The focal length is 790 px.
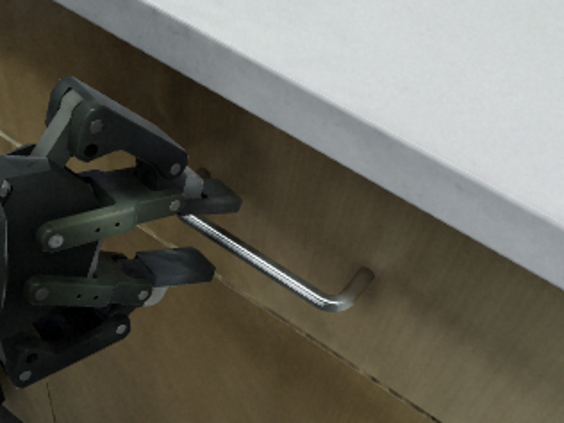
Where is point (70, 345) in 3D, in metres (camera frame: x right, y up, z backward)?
(-0.093, -0.059, -0.340)

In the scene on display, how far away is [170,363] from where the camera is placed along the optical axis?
599mm

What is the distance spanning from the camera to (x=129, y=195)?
32.1 cm

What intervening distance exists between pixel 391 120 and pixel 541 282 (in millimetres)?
95

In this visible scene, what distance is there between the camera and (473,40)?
13.49 inches

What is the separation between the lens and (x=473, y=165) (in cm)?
29.5

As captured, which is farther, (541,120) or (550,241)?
(541,120)

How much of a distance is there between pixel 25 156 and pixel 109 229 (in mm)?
44

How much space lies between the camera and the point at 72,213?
302mm

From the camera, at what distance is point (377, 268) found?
0.389m

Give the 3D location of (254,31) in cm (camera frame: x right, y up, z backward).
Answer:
(-1.2, 7.4, -32.8)

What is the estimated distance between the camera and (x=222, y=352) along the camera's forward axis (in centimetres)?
53.7

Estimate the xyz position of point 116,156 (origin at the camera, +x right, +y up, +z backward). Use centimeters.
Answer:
(-9.8, 3.3, -46.4)

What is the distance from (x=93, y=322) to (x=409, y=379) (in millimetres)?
173

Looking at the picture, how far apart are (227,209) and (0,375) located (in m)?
0.666

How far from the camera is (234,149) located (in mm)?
396

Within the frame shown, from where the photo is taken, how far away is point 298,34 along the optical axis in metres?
0.331

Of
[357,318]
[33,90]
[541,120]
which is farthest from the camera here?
[33,90]

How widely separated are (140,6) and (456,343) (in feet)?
0.707

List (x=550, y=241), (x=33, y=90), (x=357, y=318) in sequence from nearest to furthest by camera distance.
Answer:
1. (x=550, y=241)
2. (x=357, y=318)
3. (x=33, y=90)

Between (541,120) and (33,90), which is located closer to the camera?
(541,120)

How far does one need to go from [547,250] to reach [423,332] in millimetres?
118

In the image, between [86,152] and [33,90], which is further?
[33,90]
